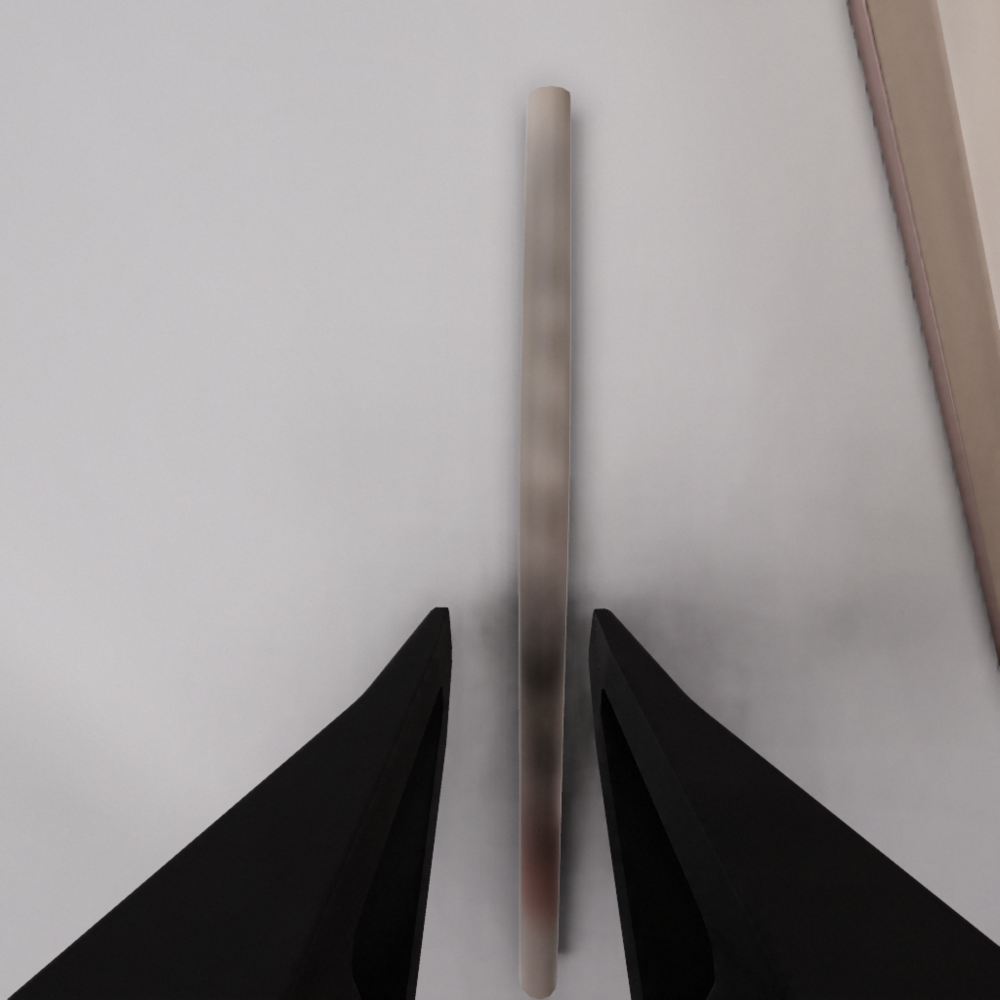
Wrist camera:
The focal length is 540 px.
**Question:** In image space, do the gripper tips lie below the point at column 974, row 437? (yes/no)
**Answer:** Yes.

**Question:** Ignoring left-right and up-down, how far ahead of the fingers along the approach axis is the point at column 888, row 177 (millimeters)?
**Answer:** 48 millimeters.

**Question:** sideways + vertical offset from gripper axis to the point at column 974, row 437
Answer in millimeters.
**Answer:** Right 95 millimeters / up 32 millimeters.

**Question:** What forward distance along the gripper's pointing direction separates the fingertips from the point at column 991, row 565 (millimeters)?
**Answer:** 19 millimeters.

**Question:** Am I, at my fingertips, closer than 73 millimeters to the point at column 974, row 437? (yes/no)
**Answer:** No.

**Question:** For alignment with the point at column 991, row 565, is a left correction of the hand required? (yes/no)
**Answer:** No.

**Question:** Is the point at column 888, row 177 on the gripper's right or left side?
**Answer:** Right.

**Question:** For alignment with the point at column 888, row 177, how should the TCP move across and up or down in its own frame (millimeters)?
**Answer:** Right 73 millimeters / up 78 millimeters.

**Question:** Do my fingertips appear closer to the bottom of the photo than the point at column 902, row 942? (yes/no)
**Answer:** No.

